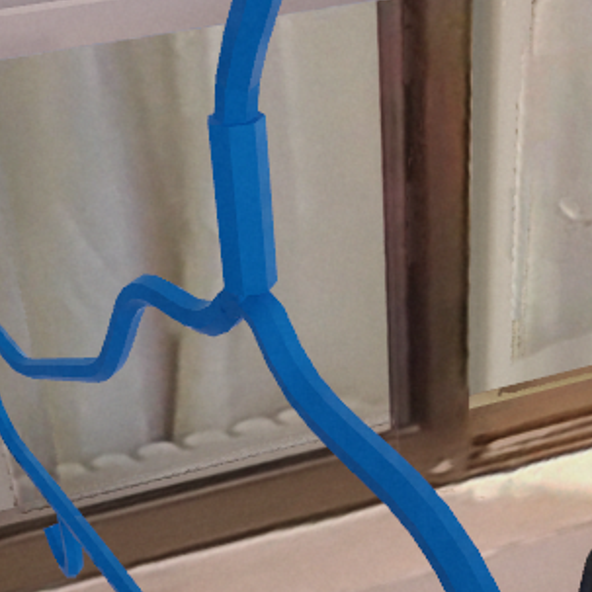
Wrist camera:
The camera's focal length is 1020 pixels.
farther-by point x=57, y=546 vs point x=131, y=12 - 0.201 m
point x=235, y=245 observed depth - 0.140 m
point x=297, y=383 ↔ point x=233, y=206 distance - 0.026 m
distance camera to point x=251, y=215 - 0.139 m
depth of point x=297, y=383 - 0.141 m
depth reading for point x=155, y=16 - 0.132 m
